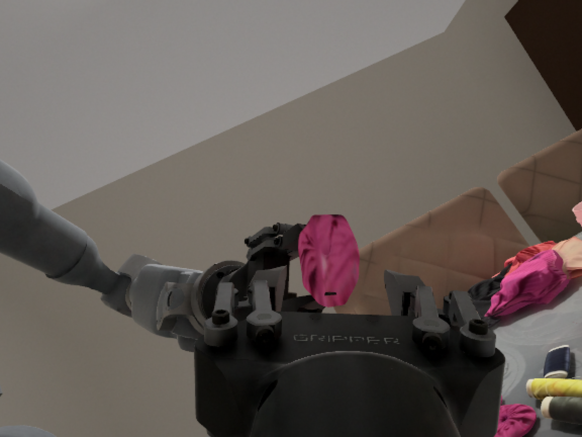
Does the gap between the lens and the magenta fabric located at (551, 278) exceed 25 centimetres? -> yes
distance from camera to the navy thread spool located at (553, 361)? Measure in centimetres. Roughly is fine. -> 37 centimetres
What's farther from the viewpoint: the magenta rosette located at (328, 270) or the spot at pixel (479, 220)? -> the spot at pixel (479, 220)
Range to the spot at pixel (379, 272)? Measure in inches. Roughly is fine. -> 32 inches
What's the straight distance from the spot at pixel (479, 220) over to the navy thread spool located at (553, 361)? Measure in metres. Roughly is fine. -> 0.53 metres
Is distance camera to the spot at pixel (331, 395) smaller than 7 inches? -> yes
